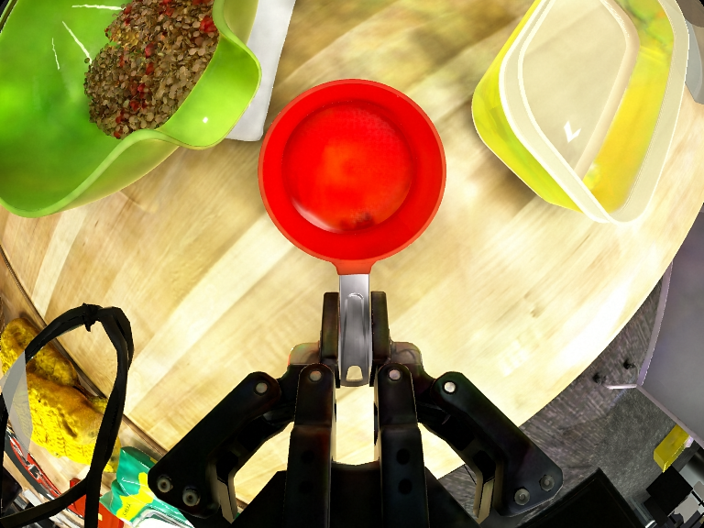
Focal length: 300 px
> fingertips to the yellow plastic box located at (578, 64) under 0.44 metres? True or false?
true
